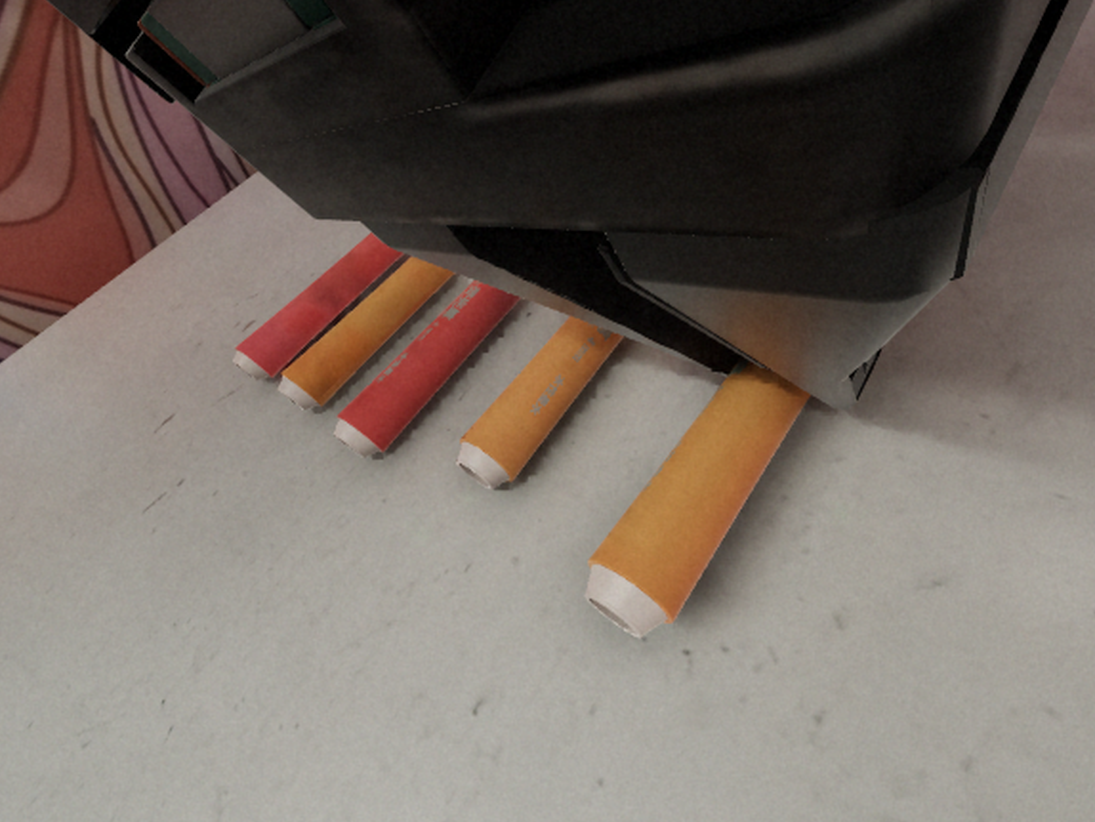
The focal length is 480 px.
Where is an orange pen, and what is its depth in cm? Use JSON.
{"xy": [725, 462], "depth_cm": 7.8}
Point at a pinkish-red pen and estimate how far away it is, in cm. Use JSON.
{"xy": [330, 300], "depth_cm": 20.5}
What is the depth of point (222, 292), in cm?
29.0
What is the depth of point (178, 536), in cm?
16.0
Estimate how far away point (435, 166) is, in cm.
3.5
